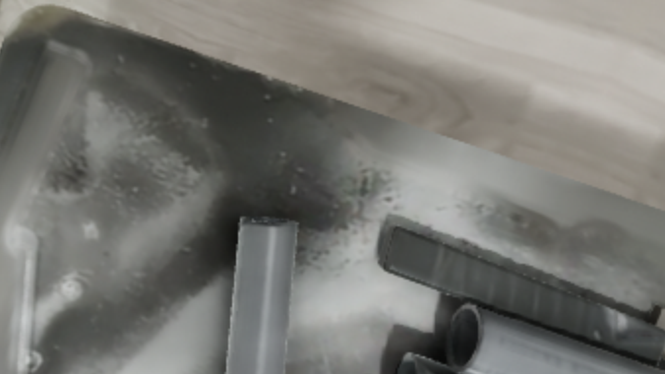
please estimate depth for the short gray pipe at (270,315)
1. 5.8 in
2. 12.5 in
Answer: 1
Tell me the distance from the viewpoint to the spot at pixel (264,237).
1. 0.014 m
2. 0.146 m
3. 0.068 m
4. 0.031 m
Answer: 2
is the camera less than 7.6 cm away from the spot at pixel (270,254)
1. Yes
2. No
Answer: 2
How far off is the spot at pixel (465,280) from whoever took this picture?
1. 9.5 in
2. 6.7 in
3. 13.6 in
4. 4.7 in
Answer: 2
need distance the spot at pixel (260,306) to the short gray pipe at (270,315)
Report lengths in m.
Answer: 0.005 m.
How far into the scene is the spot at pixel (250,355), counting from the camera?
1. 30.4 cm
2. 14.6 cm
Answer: 2
